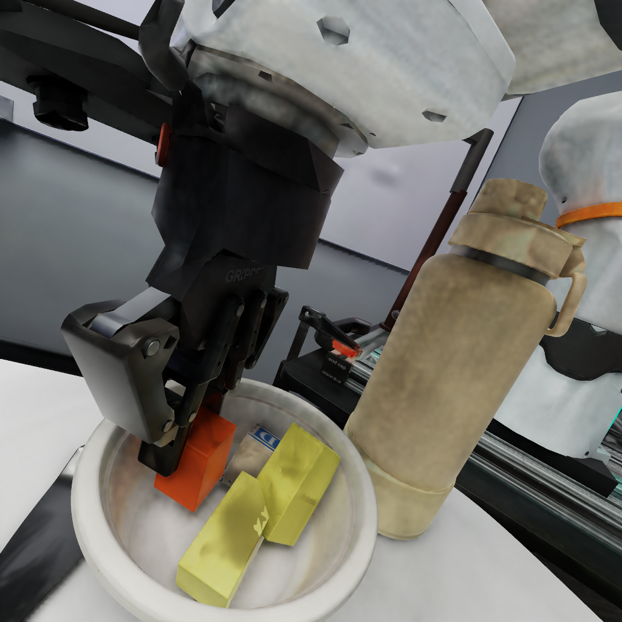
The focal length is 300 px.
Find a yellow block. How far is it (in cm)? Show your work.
Position in the image: (283, 472)
Endpoints: (261, 470), (318, 503)
Size in the image = √((318 - 261)² + (503 - 470)²) = 66 px
Real size ≈ 4.1 cm
Distance from the camera = focal length × real size / size in the image = 300 × 4.1 / 66 = 18.6 cm
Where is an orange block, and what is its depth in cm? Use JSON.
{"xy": [190, 475], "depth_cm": 16.1}
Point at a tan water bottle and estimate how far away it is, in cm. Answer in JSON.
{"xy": [457, 362], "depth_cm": 18.9}
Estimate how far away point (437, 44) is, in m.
0.06
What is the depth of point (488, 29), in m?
0.06
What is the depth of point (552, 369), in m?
0.33
